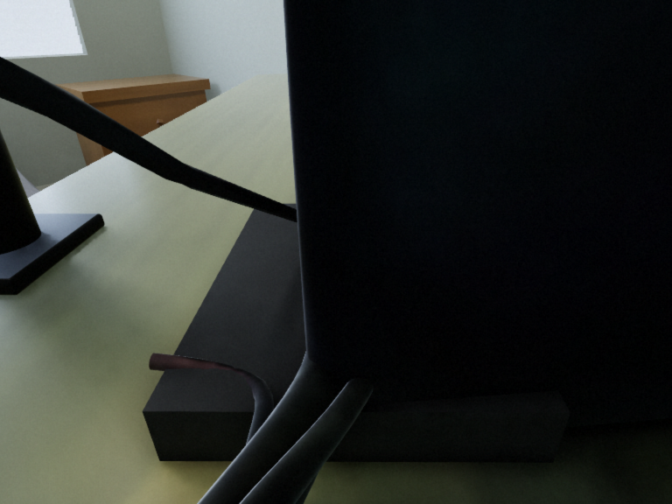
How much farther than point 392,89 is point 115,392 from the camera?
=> Around 63 mm, I think.
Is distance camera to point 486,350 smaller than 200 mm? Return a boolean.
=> true
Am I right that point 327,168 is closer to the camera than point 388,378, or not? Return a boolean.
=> true
